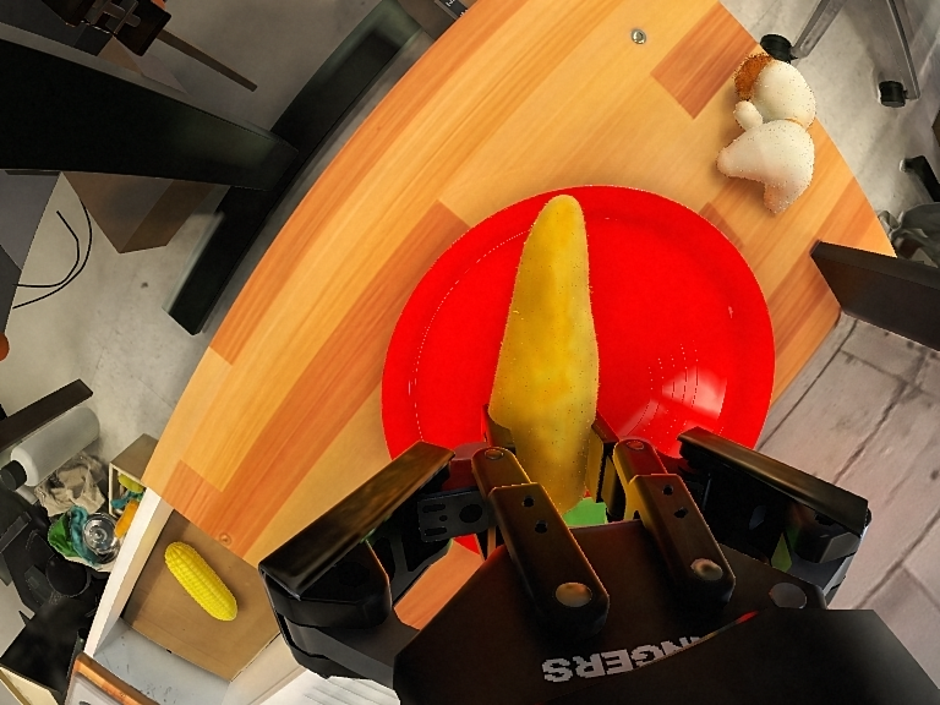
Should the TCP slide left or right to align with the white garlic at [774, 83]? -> right
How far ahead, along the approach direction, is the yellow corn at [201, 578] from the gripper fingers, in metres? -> 0.110 m
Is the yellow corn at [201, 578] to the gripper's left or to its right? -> left
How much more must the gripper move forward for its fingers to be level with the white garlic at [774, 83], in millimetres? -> 6 mm
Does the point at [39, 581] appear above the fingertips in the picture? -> no
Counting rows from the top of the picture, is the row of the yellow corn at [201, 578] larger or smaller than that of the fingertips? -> larger
